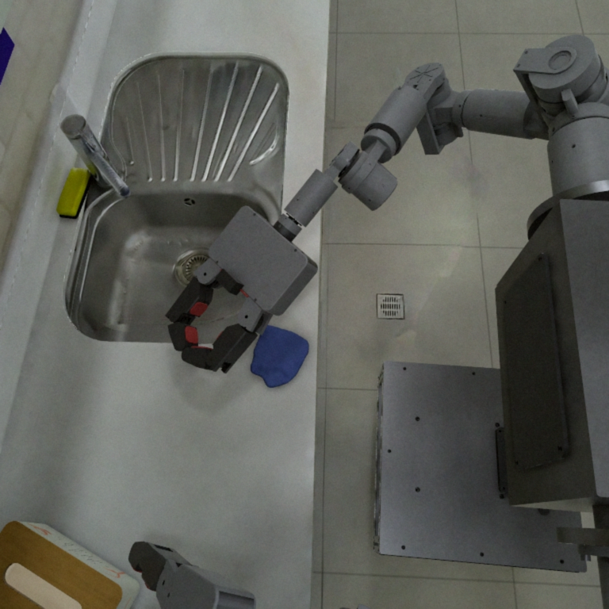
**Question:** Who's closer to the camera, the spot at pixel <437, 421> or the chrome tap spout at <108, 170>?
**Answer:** chrome tap spout at <108, 170>

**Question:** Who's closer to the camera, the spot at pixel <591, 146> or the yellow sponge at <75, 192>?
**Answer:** spot at pixel <591, 146>

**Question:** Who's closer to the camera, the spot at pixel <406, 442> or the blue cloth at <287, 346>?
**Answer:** blue cloth at <287, 346>

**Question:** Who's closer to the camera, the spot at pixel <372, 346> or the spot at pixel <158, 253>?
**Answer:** spot at pixel <158, 253>

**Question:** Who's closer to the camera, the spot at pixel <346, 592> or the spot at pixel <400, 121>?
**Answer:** spot at pixel <400, 121>

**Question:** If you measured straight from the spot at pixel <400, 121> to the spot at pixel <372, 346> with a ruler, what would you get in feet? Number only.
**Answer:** 3.9

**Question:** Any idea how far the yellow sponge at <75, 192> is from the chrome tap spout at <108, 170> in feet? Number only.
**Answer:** 0.5

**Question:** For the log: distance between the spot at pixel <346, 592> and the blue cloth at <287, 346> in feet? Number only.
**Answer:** 3.5

